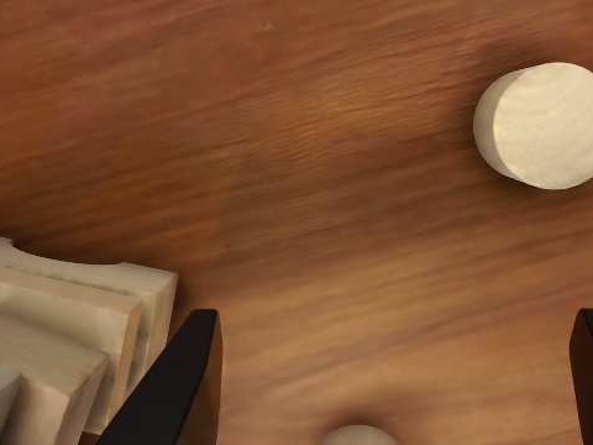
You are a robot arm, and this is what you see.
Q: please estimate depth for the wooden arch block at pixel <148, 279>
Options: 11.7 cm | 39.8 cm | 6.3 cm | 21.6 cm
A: 21.6 cm
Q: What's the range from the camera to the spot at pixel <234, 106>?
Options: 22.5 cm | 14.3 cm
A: 22.5 cm
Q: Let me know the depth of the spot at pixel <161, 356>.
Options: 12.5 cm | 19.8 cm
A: 12.5 cm
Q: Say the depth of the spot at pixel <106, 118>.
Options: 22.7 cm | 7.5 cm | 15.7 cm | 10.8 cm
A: 22.7 cm
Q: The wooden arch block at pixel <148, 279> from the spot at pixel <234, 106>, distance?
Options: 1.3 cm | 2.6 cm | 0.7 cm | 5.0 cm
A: 5.0 cm
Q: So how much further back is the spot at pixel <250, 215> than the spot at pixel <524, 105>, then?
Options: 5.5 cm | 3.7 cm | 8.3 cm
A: 3.7 cm
